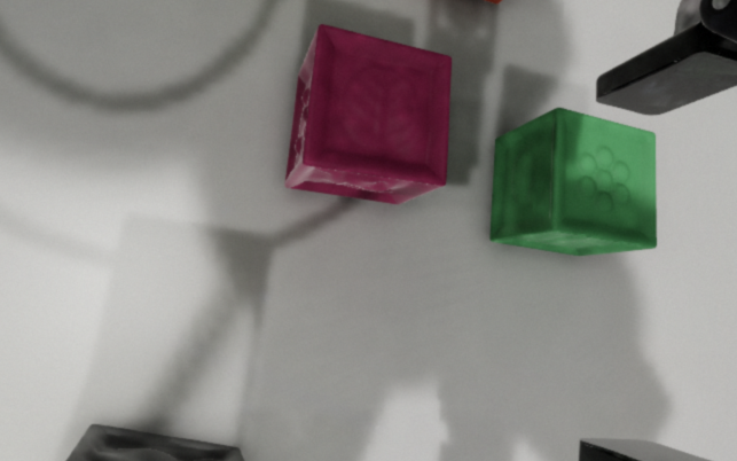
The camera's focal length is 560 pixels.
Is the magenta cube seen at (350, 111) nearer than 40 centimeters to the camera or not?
Yes.

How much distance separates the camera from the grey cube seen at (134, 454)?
Roughly 19.3 centimeters.

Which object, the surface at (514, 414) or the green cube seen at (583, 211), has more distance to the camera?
The surface at (514, 414).

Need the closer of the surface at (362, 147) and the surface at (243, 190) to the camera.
The surface at (362, 147).

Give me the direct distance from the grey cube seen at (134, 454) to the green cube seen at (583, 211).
Roughly 18.6 centimeters.

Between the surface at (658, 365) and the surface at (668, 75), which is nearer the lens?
The surface at (668, 75).

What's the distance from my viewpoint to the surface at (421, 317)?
Roughly 25.9 centimeters.

